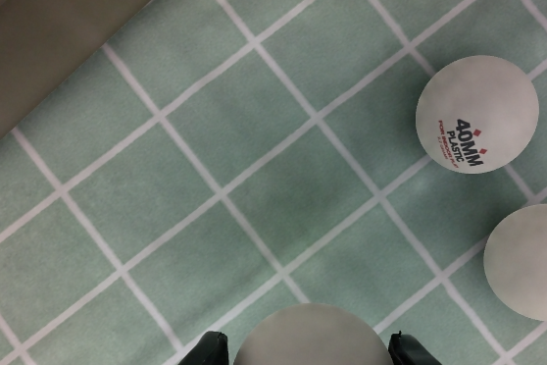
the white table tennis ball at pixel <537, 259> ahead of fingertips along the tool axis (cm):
3.3
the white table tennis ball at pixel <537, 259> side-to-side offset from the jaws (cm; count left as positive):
-7.1
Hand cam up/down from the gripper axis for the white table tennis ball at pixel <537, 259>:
up
